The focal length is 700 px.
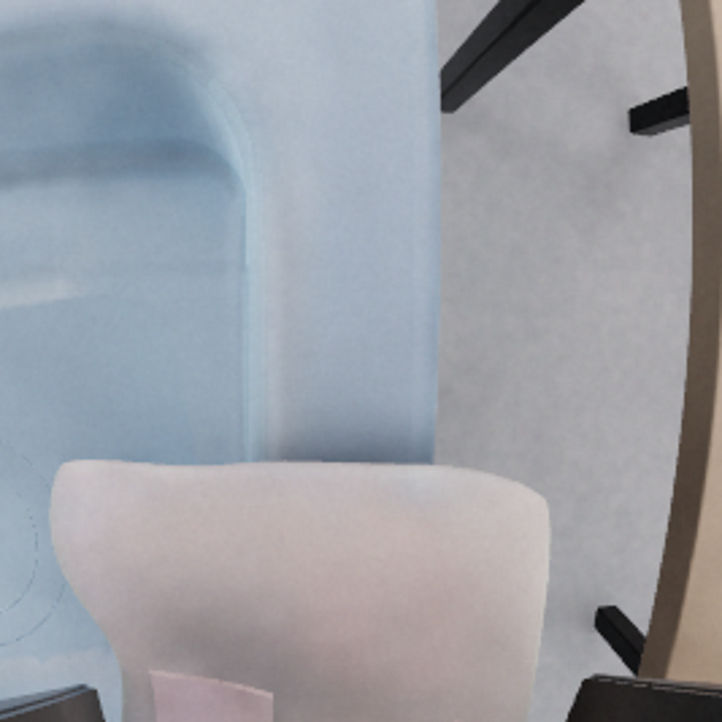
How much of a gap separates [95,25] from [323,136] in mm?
38

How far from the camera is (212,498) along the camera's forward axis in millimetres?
86

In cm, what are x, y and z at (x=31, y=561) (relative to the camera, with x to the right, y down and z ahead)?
(-8.0, 4.7, 15.2)

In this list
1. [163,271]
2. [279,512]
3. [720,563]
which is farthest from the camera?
[720,563]

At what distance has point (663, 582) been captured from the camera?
0.25 meters

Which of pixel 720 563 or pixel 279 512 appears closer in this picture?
pixel 279 512

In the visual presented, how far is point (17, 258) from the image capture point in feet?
0.47

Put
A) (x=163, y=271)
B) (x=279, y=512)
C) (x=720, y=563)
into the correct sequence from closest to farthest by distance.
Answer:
(x=279, y=512)
(x=163, y=271)
(x=720, y=563)

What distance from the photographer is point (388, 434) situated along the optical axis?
0.10m

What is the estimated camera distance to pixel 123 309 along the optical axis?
146 millimetres

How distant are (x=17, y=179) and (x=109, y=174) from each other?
0.83 inches

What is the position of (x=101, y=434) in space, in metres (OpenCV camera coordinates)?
(-0.058, 0.015, 0.148)

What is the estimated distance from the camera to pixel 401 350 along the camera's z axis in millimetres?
98

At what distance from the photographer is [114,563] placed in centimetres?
8.3

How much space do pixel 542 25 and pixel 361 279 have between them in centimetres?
53.3

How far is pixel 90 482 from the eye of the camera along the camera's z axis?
0.09m

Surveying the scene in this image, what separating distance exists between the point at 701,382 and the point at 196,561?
21.4 centimetres

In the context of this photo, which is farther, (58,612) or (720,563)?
(720,563)

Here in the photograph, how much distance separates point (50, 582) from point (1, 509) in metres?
0.02

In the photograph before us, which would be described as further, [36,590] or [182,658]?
[36,590]

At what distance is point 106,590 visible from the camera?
0.275 feet

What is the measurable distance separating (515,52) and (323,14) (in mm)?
589

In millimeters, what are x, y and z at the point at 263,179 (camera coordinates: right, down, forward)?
(-13, -25, 95)
